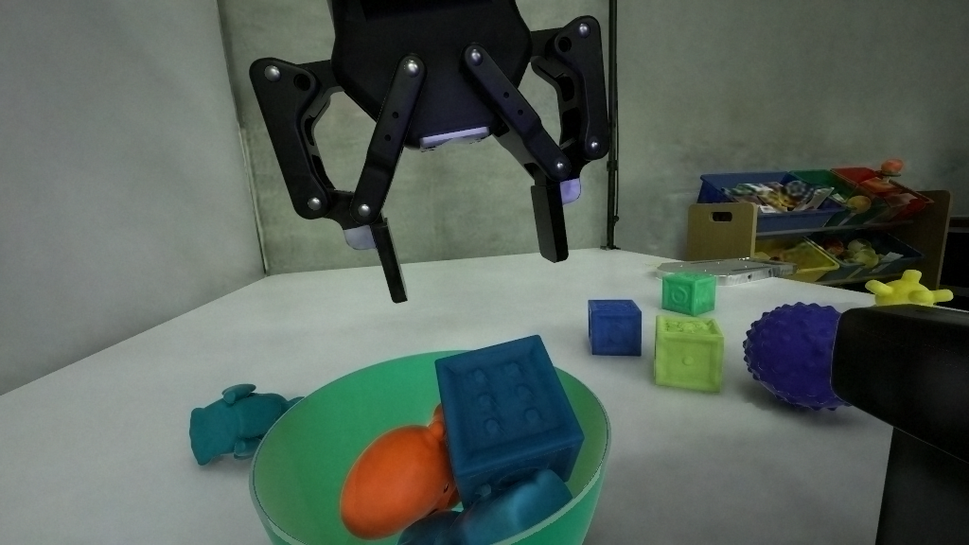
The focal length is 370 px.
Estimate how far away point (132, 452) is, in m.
0.29
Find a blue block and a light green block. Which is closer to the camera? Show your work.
Blue block: at (511, 404), depth ~ 16.0 cm
Light green block: at (679, 346), depth ~ 33.7 cm
Comparison: 16.0 < 33.7
Closer to the camera: blue block
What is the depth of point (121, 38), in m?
0.64
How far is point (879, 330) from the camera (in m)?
0.07
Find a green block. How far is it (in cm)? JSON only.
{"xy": [680, 292], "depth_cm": 55.7}
